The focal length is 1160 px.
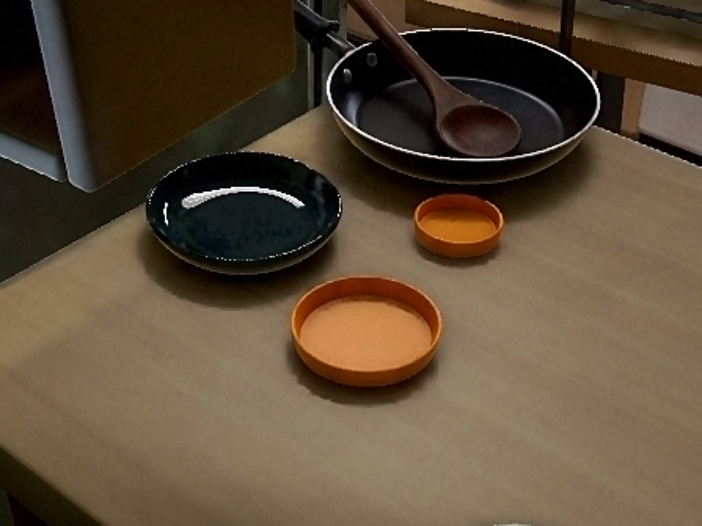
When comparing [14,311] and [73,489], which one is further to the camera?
[14,311]

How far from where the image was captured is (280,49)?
0.443 metres

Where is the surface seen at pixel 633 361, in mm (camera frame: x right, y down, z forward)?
(166, 58, 678)

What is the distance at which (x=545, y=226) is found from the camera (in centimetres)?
78.8

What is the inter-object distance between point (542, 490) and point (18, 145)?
1.080 feet

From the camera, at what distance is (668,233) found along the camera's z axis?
2.572 ft

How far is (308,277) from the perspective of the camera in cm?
74.0

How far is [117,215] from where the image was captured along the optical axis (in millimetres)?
1122

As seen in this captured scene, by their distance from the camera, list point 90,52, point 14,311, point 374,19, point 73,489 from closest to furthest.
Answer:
point 90,52
point 73,489
point 14,311
point 374,19

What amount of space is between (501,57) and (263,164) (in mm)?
245

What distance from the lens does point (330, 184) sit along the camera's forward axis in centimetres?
78.6

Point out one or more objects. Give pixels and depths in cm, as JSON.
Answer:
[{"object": "wooden spoon", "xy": [486, 135], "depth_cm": 86.2}, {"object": "small orange round container", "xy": [464, 222], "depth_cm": 78.6}, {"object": "dark small dish", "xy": [242, 208], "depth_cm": 79.3}]

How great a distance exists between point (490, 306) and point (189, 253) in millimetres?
190

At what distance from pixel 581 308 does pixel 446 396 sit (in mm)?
120

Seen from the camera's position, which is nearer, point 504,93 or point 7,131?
point 7,131

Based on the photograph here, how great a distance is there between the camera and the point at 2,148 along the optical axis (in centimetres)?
41.2

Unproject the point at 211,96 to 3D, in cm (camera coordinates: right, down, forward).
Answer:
(-5.1, -6.0, 42.3)

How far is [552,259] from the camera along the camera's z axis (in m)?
0.758
